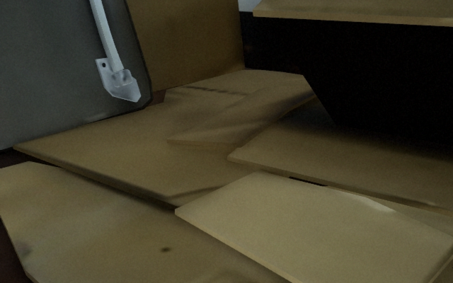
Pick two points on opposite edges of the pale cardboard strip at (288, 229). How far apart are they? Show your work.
True size: about 20.3 cm
Edge pixels: (186, 204), (444, 268)
Size in the image = sqrt((444 - 186)^2 + (268 - 204)^2) = 266 px
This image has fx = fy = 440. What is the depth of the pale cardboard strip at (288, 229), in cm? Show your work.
Depth = focal length * true size / size in the image = 440 * 20.3 / 266 = 33.6 cm
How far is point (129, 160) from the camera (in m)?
0.490
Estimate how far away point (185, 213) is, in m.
0.370
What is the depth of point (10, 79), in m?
0.548
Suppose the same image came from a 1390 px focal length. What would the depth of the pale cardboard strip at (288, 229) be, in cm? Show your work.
Depth = focal length * true size / size in the image = 1390 * 20.3 / 266 = 106.1 cm
